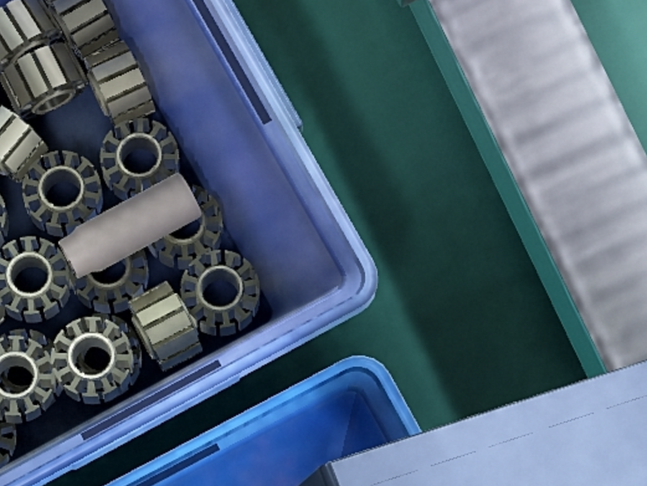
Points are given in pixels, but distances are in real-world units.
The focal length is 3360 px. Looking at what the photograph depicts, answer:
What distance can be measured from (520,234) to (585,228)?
1.05 inches

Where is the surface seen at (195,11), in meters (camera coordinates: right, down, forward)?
(-0.027, -0.048, 0.706)

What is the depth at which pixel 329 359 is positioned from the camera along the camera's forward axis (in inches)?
29.51

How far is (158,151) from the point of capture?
2.445 feet

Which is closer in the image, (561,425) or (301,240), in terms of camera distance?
(561,425)

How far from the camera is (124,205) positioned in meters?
0.733

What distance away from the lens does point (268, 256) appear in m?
0.734

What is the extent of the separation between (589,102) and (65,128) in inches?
4.83

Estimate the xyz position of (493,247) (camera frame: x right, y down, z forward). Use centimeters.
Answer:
(3.8, 0.1, 75.6)

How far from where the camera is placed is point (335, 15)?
2.517 feet

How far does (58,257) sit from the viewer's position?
740 millimetres

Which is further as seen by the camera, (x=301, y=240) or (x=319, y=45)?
(x=319, y=45)

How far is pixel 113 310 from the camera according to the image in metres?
0.749

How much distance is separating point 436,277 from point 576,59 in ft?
0.219

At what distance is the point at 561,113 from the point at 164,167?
95 millimetres

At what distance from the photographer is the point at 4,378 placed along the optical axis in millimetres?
733

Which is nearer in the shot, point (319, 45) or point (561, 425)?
point (561, 425)
